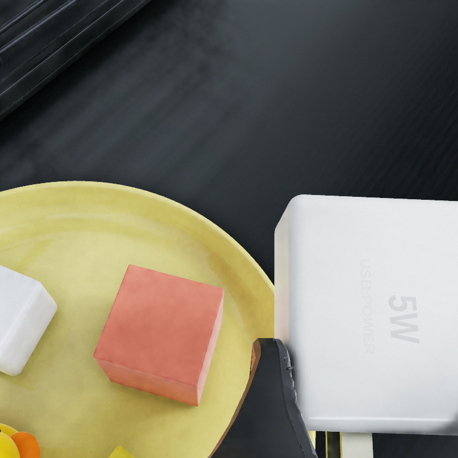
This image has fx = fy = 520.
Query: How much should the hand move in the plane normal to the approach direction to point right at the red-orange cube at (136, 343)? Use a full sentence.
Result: The gripper should go 6.3 cm to the left and 2.0 cm down.
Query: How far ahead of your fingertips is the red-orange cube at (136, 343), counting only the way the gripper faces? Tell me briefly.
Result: It's 4.7 cm.
